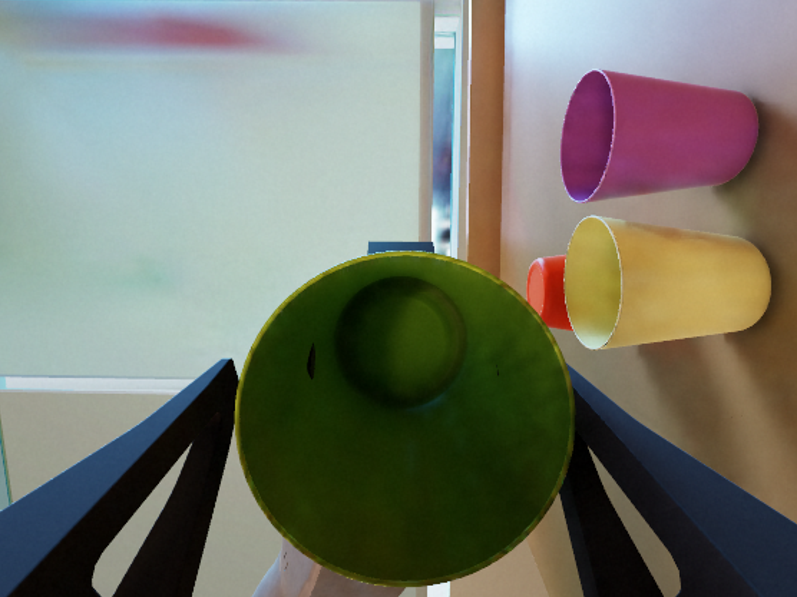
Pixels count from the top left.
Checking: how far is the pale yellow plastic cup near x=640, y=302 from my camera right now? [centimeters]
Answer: 22.1 centimeters
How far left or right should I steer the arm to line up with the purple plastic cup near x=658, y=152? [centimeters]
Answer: 14.3 centimeters to the right
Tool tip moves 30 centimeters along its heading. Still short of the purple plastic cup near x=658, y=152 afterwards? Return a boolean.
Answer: false
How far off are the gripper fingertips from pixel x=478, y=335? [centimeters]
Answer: 5.1 centimeters
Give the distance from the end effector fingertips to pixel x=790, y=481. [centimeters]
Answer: 23.4 centimeters
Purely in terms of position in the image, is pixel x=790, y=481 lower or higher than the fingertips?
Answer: lower
